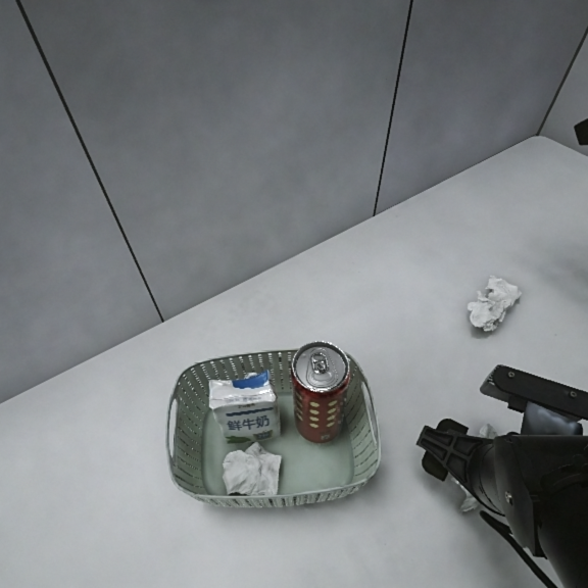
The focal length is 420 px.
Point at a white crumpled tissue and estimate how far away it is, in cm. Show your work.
Pixel: (258, 466)
Endpoints: (223, 468), (279, 468)
Span in pixels = 279 - 223 = 56 px
Physical span ≈ 6.4 cm
Distance = focal length × physical span / span in pixels = 420 × 6.4 / 56 = 48.0 cm
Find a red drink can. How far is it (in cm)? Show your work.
Pixel: (324, 386)
Endpoints: (292, 392), (347, 392)
Span in pixels = 347 - 292 = 55 px
Physical span ≈ 5.4 cm
Distance = focal length × physical span / span in pixels = 420 × 5.4 / 55 = 41.2 cm
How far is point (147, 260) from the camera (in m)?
0.55
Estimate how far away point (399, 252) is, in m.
0.67
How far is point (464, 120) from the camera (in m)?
0.67
